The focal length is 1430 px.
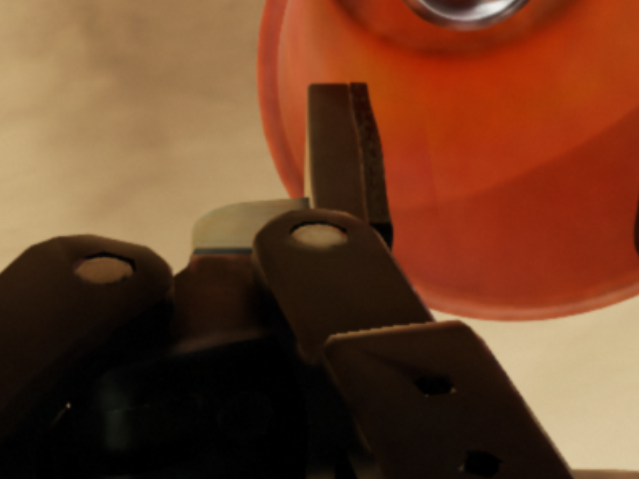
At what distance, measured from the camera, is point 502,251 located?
21.9 centimetres

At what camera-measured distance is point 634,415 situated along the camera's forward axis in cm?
32.2

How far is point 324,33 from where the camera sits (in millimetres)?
246

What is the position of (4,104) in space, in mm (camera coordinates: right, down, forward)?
(-62, -27, 280)

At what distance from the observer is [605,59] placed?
0.250m

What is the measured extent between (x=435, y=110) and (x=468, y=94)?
0.010 metres

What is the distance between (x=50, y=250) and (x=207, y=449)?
0.022 meters

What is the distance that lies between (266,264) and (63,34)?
6.49 inches

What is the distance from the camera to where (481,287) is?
210 millimetres

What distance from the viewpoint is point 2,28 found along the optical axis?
0.893 ft

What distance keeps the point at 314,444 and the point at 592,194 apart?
12.8 centimetres

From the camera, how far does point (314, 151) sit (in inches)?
5.81

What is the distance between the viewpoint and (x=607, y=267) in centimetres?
21.0

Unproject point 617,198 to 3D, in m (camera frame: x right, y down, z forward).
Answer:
(0.046, -0.006, 0.222)

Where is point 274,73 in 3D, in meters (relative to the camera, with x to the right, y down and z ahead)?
(-0.006, -0.022, 0.189)

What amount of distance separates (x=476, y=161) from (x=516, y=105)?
0.065 ft

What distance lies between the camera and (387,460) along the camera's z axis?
9.1cm

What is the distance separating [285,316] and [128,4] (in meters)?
0.169
